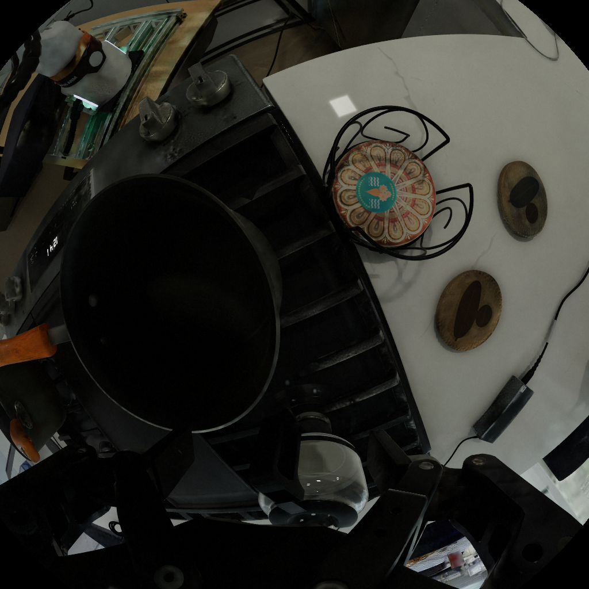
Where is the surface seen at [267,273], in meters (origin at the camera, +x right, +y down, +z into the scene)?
(-0.013, -0.010, 0.120)

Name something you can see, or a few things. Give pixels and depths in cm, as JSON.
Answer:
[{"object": "dark pot", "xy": [197, 279], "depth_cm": 23.5}, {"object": "glass coffee carafe", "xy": [314, 492], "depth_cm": 19.1}, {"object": "range knob", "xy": [211, 81], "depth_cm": 18.6}, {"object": "cast iron grate", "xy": [393, 380], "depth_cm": 25.3}, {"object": "wire basket", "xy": [347, 124], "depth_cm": 15.1}, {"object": "round coaster", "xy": [531, 205], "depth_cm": 21.0}]

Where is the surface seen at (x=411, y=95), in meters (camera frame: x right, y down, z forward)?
(0.131, -0.223, 0.203)

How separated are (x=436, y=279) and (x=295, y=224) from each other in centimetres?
16.9

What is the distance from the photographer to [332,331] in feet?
0.972

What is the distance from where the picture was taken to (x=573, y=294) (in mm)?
241

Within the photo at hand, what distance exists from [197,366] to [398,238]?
222 millimetres

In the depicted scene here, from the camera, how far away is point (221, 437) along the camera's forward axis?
288 mm

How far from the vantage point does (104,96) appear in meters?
0.323

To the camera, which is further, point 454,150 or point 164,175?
point 454,150

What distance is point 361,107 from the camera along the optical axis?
0.213 meters

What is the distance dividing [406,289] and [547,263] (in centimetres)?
24.6

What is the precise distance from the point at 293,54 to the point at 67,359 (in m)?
1.517

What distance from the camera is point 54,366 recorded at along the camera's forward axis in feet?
1.103

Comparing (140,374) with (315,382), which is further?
(315,382)

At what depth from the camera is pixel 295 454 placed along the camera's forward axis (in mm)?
222

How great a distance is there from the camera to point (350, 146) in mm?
226

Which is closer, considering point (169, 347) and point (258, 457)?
point (258, 457)
